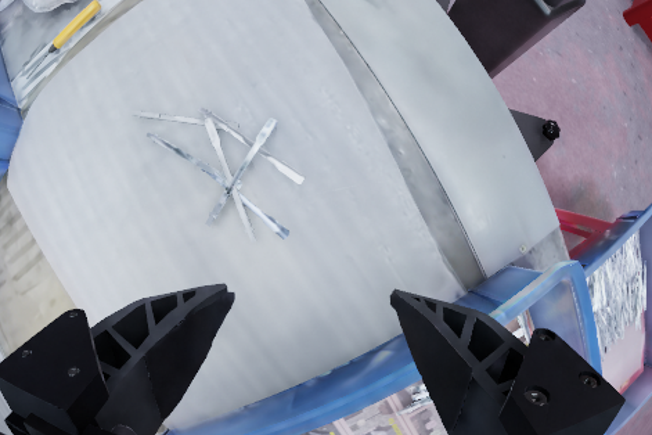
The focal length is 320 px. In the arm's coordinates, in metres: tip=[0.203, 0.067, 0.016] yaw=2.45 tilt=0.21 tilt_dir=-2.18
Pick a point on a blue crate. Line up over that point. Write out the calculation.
Blue crate: at (309, 398)
Going straight down, the gripper lands at: (317, 258)
Offset right in the picture ~ -0.001 m
Offset up in the picture ~ -0.101 m
Picture right, in the arm's axes = (cos(yaw), sin(yaw)) = (cos(2.45), sin(2.45)) = (-0.770, 0.638)
Picture up, in the arm's axes = (-sin(yaw), cos(yaw)) = (-0.638, -0.770)
Move = offset right * picture right + offset up * picture up = -0.001 * (-0.770, 0.638) + (-0.101) * (-0.638, -0.770) = (0.065, 0.077) m
New position = tip + move = (0.203, 0.067) + (0.065, 0.077) = (0.268, 0.144) m
Length of the move = sqrt(0.065**2 + 0.077**2) = 0.101 m
Lined up before the move (within 0.02 m)? 0.101 >= 0.02, so no
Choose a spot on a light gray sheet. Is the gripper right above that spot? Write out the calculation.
Light gray sheet: at (143, 205)
Going straight down, the gripper lands at: (317, 258)
Offset right in the picture ~ -0.149 m
Offset up in the picture ~ 0.035 m
Picture right, in the arm's axes = (cos(yaw), sin(yaw)) = (cos(2.45), sin(2.45)) = (-0.770, 0.638)
Picture up, in the arm's axes = (-sin(yaw), cos(yaw)) = (-0.638, -0.770)
Move = offset right * picture right + offset up * picture up = -0.149 * (-0.770, 0.638) + 0.035 * (-0.638, -0.770) = (0.092, -0.122) m
New position = tip + move = (0.203, 0.067) + (0.092, -0.122) = (0.295, -0.055) m
Length of the move = sqrt(0.092**2 + (-0.122)**2) = 0.153 m
Lined up (within 0.02 m)? 0.153 >= 0.02, so no
